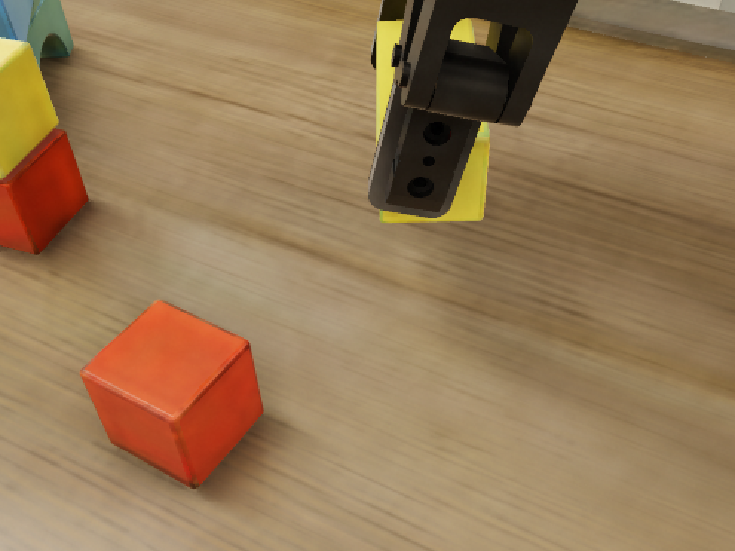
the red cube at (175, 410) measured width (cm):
4.1
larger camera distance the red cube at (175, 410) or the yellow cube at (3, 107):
yellow cube
